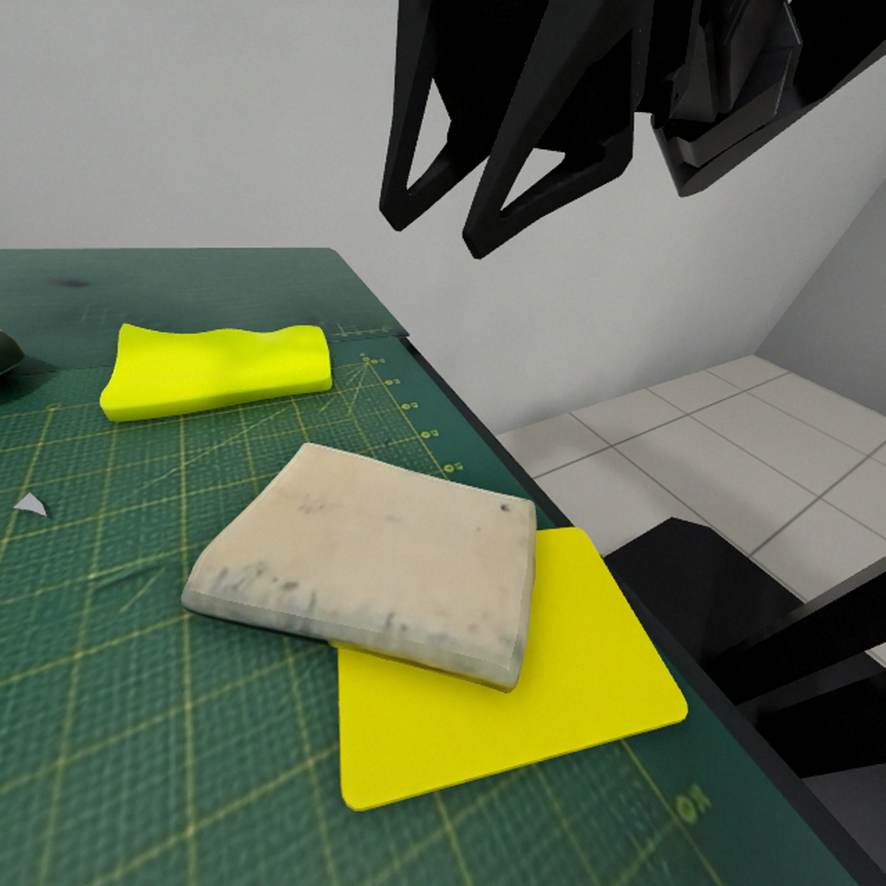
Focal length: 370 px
> What's farther from the viewpoint: the neon yellow cloth seen at x=180, y=384 or the beige block seen at x=417, y=566?
The neon yellow cloth sits farther back.
> How wide do my fingers need to spread to hold the beige block seen at x=417, y=566? (Unit: millimetres)
68 millimetres
> Give an estimate of the overall length of the beige block seen at x=417, y=566. (Unit: millimetres)
I'd put the beige block seen at x=417, y=566 at 102 millimetres.
> For this image, determine the depth of the flat yellow rectangle seen at x=616, y=690. (Unit: millimetres)
It's 107 millimetres away.
